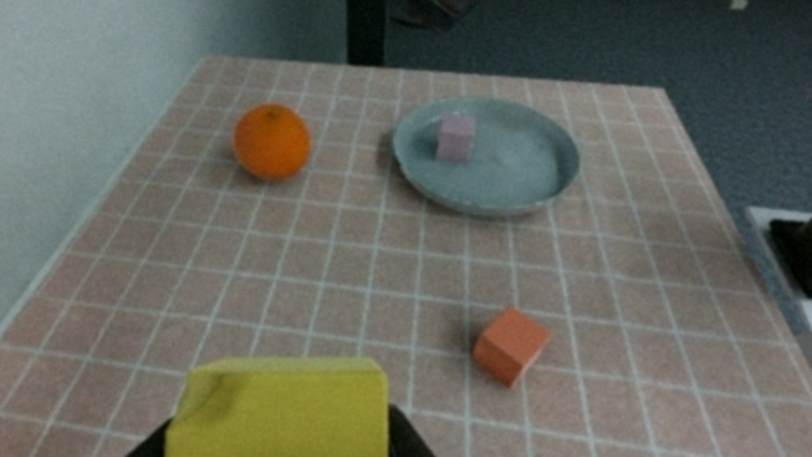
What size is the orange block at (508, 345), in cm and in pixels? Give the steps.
Real size ~ 4.7 cm
Opposite edges: (488, 371), (530, 319)
Apparent size = sqrt((530 - 488)**2 + (371 - 319)**2) = 67 px
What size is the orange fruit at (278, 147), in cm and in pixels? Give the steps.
Real size ~ 7.2 cm
Opposite edges: (244, 113), (300, 169)
Apparent size = sqrt((300 - 244)**2 + (169 - 113)**2) = 79 px
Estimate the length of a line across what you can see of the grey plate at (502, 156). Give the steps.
Real size ~ 18.2 cm
Opposite edges: (393, 146), (580, 165)
Apparent size = sqrt((580 - 393)**2 + (165 - 146)**2) = 188 px
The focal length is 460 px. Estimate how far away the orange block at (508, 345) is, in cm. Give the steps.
Depth = focal length * real size / apparent size = 460 * 4.7 / 67 = 32.3 cm
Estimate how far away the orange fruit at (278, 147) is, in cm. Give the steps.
Depth = focal length * real size / apparent size = 460 * 7.2 / 79 = 41.9 cm
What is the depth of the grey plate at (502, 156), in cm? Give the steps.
Depth = focal length * real size / apparent size = 460 * 18.2 / 188 = 44.5 cm
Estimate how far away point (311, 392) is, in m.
0.07
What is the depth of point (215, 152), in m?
0.48
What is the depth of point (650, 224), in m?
0.41
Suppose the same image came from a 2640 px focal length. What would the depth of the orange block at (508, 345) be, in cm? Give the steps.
Depth = focal length * real size / apparent size = 2640 * 4.7 / 67 = 185.2 cm
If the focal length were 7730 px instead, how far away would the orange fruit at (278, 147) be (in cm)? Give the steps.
Depth = focal length * real size / apparent size = 7730 * 7.2 / 79 = 704.5 cm
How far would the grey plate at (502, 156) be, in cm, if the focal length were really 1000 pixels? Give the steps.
Depth = focal length * real size / apparent size = 1000 * 18.2 / 188 = 96.8 cm
